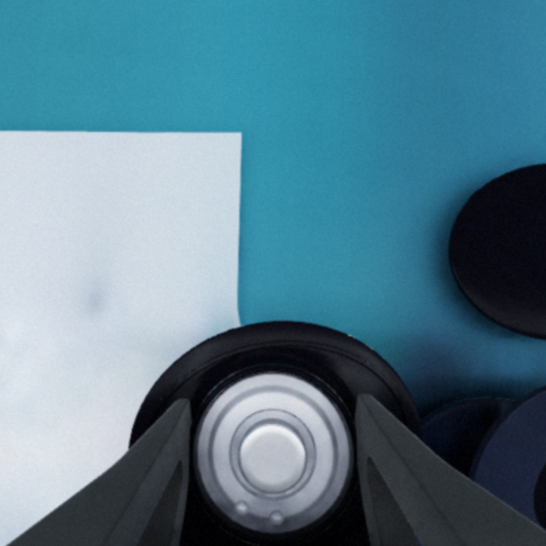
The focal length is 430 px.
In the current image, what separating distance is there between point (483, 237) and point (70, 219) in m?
0.17

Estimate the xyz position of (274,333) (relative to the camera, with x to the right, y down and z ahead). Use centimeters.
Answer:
(0.0, 1.7, 12.2)

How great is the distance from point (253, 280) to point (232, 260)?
0.039 ft

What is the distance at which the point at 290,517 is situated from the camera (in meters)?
0.11

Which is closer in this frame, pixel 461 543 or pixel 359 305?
pixel 461 543

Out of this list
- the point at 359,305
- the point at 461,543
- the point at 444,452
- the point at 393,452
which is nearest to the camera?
the point at 461,543

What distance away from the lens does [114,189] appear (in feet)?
0.60

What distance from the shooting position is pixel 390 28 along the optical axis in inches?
7.78

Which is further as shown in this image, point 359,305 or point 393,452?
point 359,305

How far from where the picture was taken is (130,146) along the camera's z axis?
185 mm

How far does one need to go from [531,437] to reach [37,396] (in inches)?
6.94

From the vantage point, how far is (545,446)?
0.13 metres

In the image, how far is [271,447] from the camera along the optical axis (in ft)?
0.35

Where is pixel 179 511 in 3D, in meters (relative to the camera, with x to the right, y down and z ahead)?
(-0.022, 0.056, 0.098)

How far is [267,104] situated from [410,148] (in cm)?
6.5

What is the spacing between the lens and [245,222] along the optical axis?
18.2 centimetres

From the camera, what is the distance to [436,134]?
190 mm

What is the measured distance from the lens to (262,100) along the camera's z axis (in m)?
0.19

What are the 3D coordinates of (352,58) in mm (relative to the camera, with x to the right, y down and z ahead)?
(35, -95, 195)

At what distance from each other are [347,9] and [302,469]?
0.20 meters

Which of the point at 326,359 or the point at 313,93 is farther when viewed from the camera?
the point at 313,93

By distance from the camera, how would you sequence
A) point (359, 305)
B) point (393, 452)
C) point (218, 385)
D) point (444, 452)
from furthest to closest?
point (359, 305) → point (444, 452) → point (218, 385) → point (393, 452)

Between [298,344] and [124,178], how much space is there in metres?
0.11
